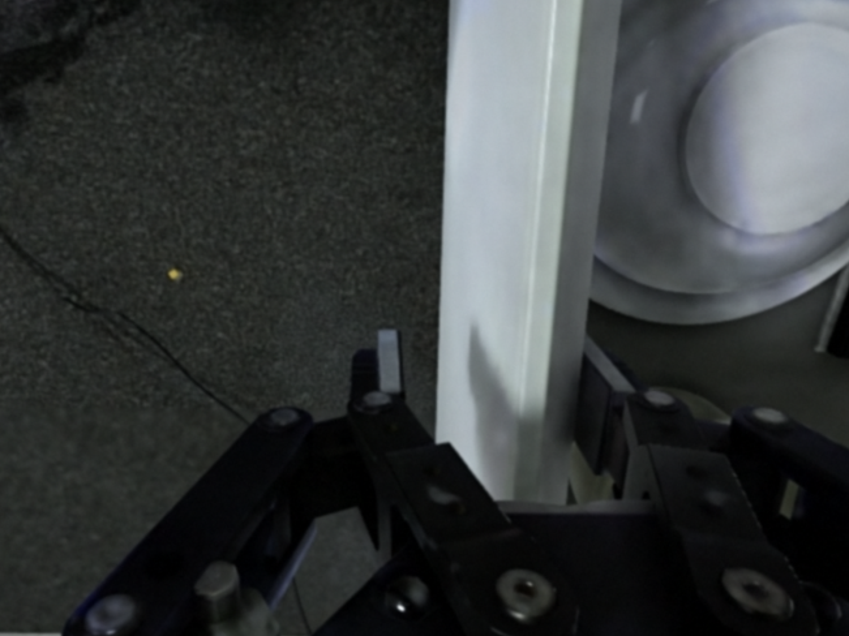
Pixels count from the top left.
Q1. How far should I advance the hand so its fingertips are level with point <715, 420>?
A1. around 2.2 inches

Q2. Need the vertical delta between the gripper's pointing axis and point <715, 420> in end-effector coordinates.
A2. down by 2.0 inches

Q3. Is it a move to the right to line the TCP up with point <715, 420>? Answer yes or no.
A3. yes

